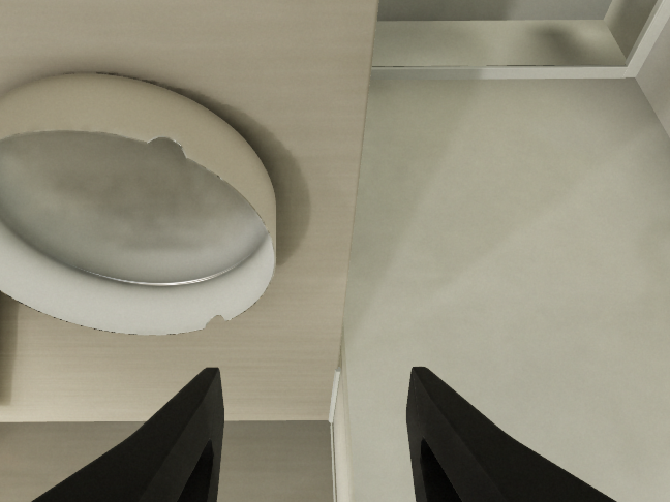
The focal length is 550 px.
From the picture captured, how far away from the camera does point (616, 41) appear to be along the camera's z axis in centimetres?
55.1

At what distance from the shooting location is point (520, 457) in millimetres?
73

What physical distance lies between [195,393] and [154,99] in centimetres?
10.8

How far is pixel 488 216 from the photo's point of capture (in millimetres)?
421

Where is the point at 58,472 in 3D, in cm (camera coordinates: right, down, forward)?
(-19.5, 15.7, 36.6)

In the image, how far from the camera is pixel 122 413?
0.380 metres

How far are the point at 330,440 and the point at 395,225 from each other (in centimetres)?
16.4

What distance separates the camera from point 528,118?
1.623 ft

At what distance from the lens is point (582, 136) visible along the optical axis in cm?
48.2

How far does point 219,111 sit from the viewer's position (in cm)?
18.5

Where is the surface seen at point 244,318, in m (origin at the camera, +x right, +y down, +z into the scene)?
(-0.048, 0.036, 0.286)

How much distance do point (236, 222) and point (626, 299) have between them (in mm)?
283

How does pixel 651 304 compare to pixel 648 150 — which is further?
pixel 648 150

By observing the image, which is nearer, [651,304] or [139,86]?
[139,86]

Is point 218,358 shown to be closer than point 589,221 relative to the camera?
Yes

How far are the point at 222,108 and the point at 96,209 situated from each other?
72mm

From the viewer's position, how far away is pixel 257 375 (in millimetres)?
339
